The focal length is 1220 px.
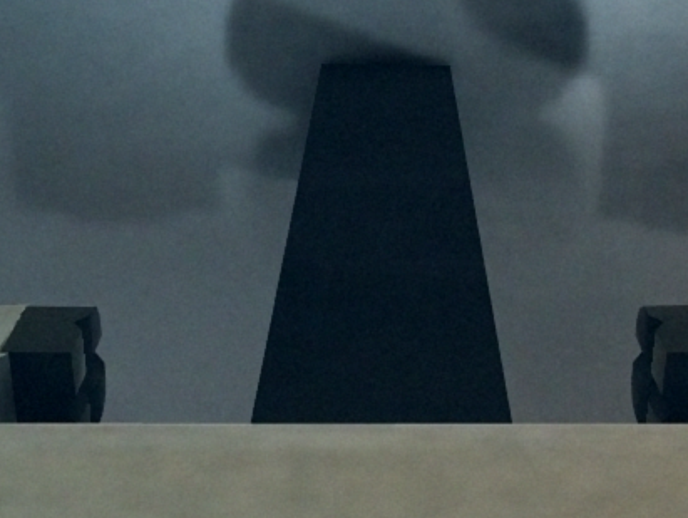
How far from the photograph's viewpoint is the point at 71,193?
140.3cm

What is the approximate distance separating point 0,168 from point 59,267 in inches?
5.29

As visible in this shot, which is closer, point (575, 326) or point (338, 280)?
point (338, 280)

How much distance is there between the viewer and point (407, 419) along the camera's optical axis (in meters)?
0.660

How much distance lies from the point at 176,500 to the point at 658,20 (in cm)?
126.5

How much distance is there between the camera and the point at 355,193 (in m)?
0.969

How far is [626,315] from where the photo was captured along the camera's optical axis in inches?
56.77

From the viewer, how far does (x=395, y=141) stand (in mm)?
1087

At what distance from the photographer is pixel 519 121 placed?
1.349 meters

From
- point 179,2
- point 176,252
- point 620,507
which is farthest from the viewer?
point 176,252

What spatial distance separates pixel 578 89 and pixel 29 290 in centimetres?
67.8

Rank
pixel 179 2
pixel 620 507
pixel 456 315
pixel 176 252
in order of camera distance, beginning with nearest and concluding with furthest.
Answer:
pixel 620 507 → pixel 456 315 → pixel 179 2 → pixel 176 252

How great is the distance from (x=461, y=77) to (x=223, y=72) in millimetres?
260

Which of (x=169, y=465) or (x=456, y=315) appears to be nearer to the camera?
(x=169, y=465)

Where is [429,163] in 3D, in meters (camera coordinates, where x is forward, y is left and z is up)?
(1.035, -0.072, 0.081)

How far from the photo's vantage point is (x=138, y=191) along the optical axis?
1.399 metres

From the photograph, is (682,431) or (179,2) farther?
(179,2)

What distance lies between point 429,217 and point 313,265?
12.4 cm

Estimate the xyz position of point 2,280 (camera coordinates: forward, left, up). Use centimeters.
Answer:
(145.1, 40.2, -2.5)

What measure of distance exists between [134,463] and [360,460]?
22 mm

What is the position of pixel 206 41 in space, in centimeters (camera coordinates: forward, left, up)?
(132.5, 14.9, 23.6)

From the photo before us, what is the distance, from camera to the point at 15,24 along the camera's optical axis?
1325 mm

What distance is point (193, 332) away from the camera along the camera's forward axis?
1471 millimetres
